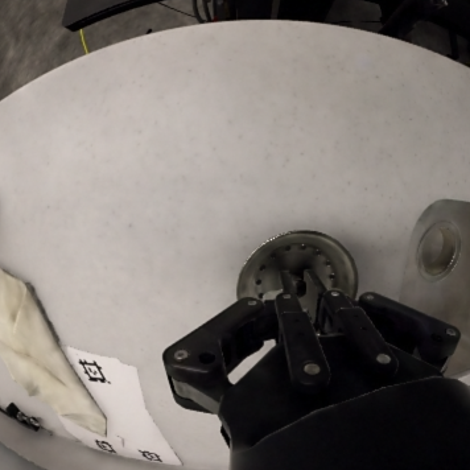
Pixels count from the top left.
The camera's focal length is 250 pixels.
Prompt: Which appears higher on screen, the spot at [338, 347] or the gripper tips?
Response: The gripper tips are higher in the picture.

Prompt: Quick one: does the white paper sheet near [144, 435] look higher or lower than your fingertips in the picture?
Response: In the picture, the white paper sheet near [144, 435] appears lower than the fingertips.

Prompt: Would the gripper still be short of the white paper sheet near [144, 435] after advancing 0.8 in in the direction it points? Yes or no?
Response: Yes

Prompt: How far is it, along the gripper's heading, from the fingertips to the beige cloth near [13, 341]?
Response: Approx. 2.6 cm.

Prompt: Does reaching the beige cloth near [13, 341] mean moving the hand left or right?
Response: Should be left.

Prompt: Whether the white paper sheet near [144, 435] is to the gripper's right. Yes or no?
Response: No

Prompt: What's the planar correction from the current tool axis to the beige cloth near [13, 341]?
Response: You'd move 37.3 cm to the left and 12.1 cm down.

